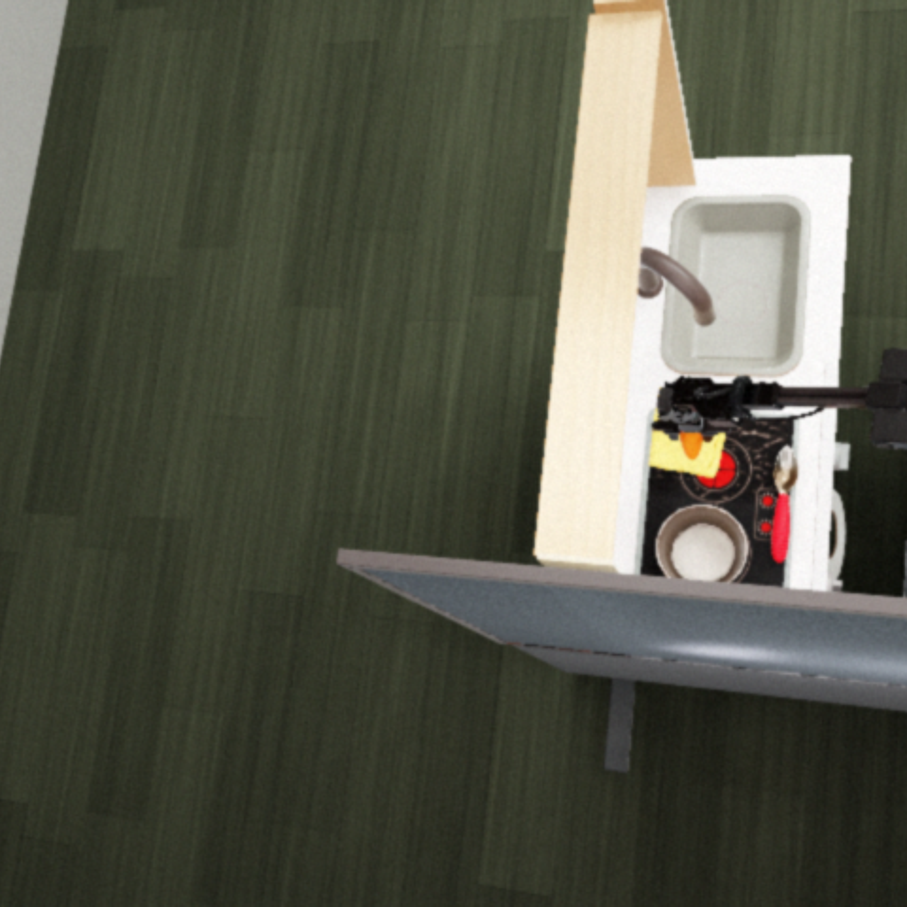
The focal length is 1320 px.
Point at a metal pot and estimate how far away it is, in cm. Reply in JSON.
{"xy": [679, 539], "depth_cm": 180.9}
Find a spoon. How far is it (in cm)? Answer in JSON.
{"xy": [781, 522], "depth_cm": 175.6}
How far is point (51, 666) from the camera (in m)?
2.691
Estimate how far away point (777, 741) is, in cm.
219.5
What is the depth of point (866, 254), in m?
2.331
